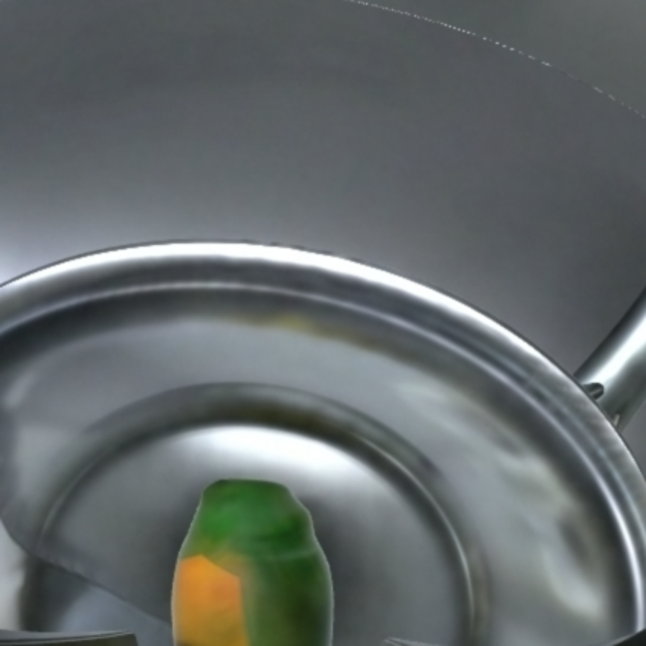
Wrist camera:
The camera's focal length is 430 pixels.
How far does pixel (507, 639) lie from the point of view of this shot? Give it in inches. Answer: 3.8in
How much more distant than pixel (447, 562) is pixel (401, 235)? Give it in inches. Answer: 1.4in
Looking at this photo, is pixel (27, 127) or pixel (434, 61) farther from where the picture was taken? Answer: Pixel (434, 61)
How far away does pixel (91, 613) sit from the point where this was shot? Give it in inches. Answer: 4.2in
